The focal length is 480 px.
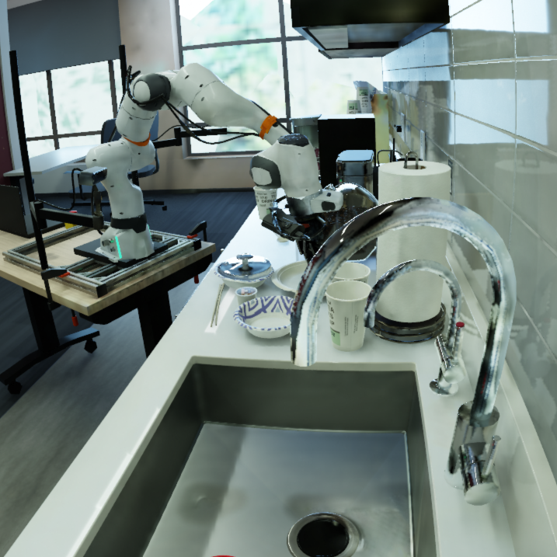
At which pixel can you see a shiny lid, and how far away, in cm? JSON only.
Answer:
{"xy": [236, 268], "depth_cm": 117.5}

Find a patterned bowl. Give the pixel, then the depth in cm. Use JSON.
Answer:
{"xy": [269, 318], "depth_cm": 104.2}

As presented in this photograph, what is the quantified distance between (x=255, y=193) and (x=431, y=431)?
1.175 m

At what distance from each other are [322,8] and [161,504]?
1010mm

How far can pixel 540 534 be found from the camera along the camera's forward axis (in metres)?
0.402

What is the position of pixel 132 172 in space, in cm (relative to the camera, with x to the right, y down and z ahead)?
(-56.7, -40.3, 178.4)

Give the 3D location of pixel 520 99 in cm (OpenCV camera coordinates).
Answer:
(31.7, -21.8, 54.1)

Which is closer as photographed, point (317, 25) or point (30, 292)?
point (317, 25)

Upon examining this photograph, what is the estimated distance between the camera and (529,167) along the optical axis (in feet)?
1.769

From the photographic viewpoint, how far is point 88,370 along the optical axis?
2.360 meters

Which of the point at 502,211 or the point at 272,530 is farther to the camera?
the point at 272,530

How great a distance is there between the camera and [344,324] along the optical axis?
87.4 cm

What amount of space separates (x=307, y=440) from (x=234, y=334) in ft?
0.854

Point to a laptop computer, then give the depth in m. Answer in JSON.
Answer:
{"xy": [14, 217], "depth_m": 1.944}

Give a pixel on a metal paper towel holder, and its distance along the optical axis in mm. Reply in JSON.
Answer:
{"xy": [392, 325], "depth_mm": 911}

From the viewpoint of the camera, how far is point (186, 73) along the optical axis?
1.132 meters

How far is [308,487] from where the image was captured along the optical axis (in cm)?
80.6

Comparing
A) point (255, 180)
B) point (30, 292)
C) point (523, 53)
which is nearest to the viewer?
point (523, 53)

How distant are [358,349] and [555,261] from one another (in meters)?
0.483

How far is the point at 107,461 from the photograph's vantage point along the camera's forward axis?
645mm

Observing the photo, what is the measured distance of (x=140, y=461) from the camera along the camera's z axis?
688 millimetres
